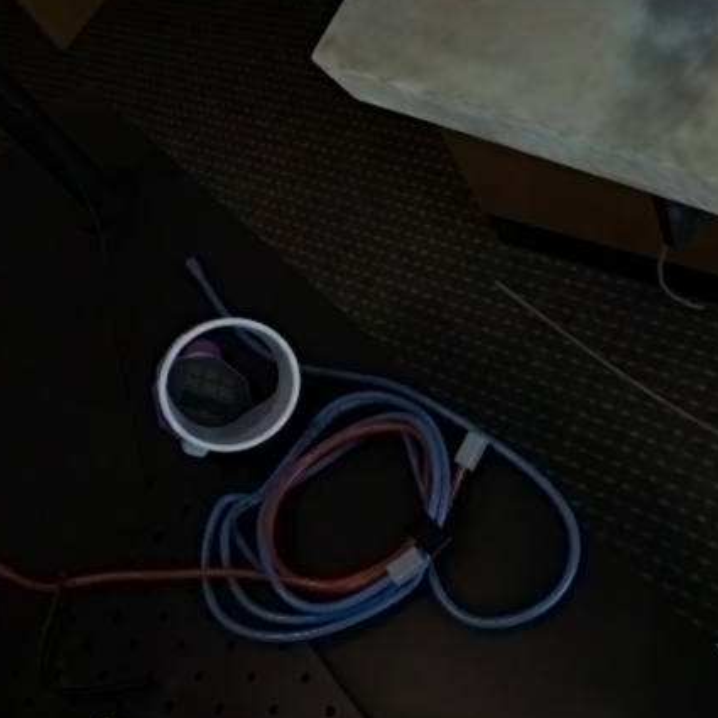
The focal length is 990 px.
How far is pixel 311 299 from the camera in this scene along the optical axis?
0.731 m

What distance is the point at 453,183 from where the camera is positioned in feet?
5.457

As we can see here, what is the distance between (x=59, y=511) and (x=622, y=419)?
824 millimetres

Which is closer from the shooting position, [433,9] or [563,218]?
[433,9]

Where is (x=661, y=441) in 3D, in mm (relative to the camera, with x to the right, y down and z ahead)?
(392, 107, 1286)

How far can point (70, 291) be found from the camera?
85.4cm

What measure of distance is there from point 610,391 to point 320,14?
3.698 feet

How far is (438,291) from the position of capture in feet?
5.126

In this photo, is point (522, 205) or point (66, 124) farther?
point (522, 205)

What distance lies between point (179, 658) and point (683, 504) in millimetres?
807

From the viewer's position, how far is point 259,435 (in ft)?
2.130

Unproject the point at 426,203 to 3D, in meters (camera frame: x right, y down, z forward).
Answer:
(0.114, -0.263, 1.666)

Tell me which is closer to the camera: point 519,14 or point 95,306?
point 519,14

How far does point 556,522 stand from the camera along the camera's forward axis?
56.6 cm

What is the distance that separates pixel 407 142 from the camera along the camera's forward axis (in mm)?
1758

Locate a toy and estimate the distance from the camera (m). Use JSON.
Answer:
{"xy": [225, 406], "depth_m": 0.683}

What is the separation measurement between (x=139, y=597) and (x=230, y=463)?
0.106 meters

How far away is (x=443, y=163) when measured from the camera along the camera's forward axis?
5.566ft
